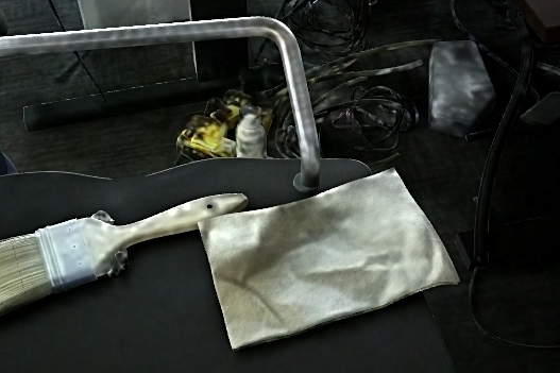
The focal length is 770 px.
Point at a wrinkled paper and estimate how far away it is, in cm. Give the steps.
Pixel: (278, 257)
Edge pixels: (214, 287), (433, 226)
Apparent size = √((433 - 214)² + (287 - 226)²) = 227 px
True size ≈ 15.9 cm
Depth = focal length · true size / apparent size = 770 · 15.9 / 227 = 53.9 cm
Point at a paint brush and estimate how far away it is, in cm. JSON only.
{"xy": [96, 248], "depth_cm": 55.7}
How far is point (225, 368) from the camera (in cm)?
50.3
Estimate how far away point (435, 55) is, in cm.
166.2
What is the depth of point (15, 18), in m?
1.94
